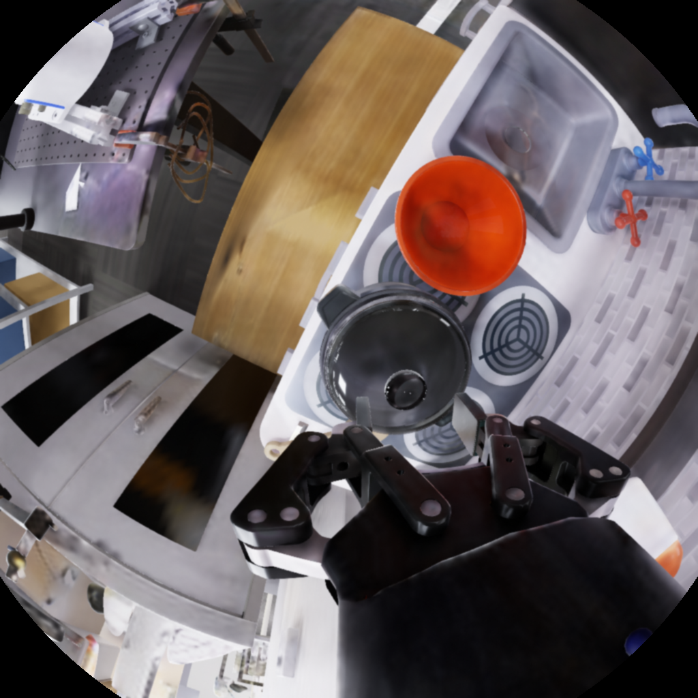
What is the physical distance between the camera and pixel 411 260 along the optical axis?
19.8cm

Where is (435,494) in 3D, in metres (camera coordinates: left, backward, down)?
(-0.024, -0.070, 0.040)

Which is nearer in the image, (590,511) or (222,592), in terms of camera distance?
(590,511)

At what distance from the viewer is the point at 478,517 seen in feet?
0.216

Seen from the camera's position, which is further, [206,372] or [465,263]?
[206,372]

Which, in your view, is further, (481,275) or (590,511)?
(481,275)

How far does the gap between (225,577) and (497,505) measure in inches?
22.14

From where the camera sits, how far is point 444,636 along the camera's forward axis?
2.3 cm

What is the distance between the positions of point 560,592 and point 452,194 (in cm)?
26.6

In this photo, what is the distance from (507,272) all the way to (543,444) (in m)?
0.142

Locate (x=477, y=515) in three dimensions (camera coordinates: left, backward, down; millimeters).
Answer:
(-37, -67, 47)

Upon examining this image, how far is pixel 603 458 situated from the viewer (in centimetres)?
7.3

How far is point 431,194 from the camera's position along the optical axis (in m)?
0.215

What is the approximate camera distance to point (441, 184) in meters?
0.205

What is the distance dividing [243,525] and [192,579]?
0.523 m

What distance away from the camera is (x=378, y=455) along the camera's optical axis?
3.63 inches

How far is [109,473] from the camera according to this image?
1.371ft
